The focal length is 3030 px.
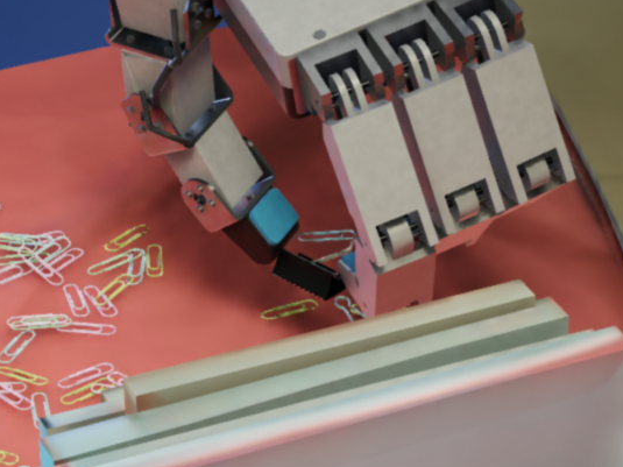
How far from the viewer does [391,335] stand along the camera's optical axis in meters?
0.94

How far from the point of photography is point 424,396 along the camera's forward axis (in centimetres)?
89.7

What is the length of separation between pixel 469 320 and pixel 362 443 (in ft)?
0.26

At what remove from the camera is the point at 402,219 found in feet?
3.95

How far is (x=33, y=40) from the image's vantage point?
3113 millimetres

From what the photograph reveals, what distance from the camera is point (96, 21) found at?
10.324 ft

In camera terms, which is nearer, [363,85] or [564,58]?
[363,85]

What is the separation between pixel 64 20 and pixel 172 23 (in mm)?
1937

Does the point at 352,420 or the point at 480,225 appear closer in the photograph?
the point at 352,420

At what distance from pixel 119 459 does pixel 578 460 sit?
0.478 ft

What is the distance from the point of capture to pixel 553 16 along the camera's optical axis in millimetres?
1575

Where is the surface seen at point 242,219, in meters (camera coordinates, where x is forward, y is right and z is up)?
(1.294, -0.029, 0.006)

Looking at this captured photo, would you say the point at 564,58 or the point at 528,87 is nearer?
the point at 528,87

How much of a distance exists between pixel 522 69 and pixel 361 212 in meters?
0.09

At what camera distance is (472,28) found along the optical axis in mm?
1209

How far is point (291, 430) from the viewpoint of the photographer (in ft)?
2.89

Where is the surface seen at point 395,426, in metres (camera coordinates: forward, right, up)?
(0.893, 0.025, -0.057)
